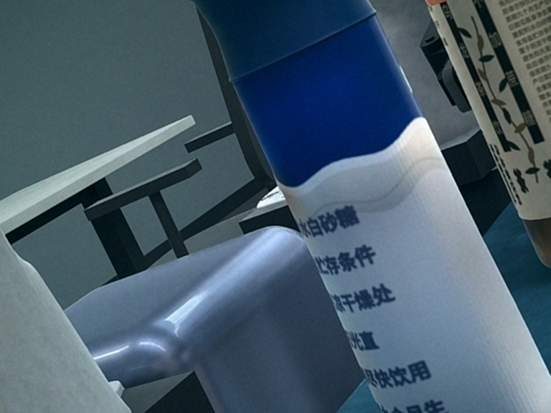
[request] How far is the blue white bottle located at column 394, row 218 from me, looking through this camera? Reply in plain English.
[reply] From the lens, the blue white bottle located at column 394, row 218 is about 14.2 inches away.
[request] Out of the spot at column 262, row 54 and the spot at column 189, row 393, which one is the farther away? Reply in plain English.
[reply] Of the spot at column 262, row 54 and the spot at column 189, row 393, the camera is farther from the spot at column 189, row 393.
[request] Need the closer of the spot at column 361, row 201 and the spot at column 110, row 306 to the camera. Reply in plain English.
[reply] In this photo, of the spot at column 361, row 201 and the spot at column 110, row 306, the one closer to the camera is the spot at column 361, row 201.
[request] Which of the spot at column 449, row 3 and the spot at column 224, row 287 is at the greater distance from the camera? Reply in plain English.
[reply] Of the spot at column 449, row 3 and the spot at column 224, row 287, the one with the larger depth is the spot at column 224, row 287.
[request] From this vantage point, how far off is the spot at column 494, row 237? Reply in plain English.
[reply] The depth at the spot at column 494, row 237 is 27.1 inches.
